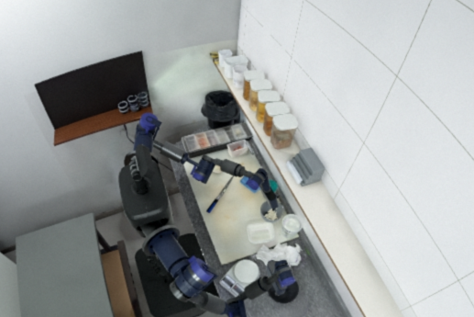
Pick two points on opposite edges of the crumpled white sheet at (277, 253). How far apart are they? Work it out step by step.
Physical size ~ 25.5 cm
Opposite edges: (256, 252), (300, 255)
Size in pixels = sqrt((300 - 256)**2 + (255 - 252)**2) = 44 px
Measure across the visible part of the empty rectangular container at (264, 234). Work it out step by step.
Physical size ~ 15.7 cm
Opposite edges: (248, 235), (273, 230)
Size in pixels = sqrt((273 - 248)**2 + (235 - 230)**2) = 25 px
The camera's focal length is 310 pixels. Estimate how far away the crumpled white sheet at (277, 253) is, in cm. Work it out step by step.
Distance from the camera = focal length * physical size / size in pixels = 310 * 25.5 / 44 = 179.7 cm
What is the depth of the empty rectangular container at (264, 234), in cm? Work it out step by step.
Distance from the camera = focal length * physical size / size in pixels = 310 * 15.7 / 25 = 194.7 cm
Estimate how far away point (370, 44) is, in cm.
89.4
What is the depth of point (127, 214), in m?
1.12
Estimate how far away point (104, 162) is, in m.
2.17
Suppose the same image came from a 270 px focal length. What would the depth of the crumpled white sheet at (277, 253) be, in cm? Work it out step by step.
Distance from the camera = focal length * physical size / size in pixels = 270 * 25.5 / 44 = 156.5 cm
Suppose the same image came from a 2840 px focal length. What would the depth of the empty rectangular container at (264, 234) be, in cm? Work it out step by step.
Distance from the camera = focal length * physical size / size in pixels = 2840 * 15.7 / 25 = 1783.5 cm
